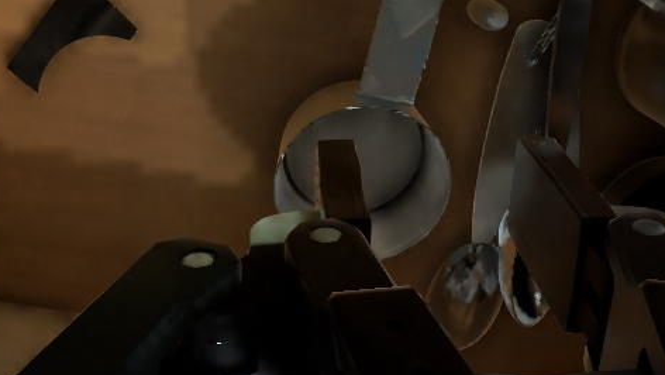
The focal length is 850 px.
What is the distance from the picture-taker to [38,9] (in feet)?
0.89

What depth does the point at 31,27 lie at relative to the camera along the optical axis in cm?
27.2

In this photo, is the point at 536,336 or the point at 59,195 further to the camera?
the point at 536,336

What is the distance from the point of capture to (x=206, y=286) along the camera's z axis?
0.11m

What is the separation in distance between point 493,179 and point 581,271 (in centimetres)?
16.1

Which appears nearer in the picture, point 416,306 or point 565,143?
point 416,306

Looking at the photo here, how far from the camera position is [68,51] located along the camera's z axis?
0.907 ft

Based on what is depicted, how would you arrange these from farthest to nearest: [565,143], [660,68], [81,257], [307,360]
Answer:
[81,257], [565,143], [660,68], [307,360]

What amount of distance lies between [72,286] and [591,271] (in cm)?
22.9

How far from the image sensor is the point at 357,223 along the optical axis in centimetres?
13.2

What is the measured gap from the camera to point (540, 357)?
1.124 ft

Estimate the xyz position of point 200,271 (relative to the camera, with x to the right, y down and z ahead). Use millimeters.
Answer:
(-18, 11, 114)

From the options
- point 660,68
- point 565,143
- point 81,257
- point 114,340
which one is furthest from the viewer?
point 81,257

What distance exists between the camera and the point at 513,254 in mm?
286

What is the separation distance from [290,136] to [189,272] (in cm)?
15.6

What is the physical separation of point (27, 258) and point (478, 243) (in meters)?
0.17

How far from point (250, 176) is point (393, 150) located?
0.169 ft

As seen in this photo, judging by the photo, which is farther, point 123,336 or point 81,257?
point 81,257

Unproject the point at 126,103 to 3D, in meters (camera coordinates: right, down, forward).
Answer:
(-0.070, -0.028, 0.285)

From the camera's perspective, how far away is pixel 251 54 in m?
0.28

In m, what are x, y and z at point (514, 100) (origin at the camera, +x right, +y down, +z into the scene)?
(0.061, -0.029, 0.284)

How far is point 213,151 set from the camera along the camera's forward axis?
0.29m

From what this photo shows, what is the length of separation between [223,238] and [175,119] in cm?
4.9
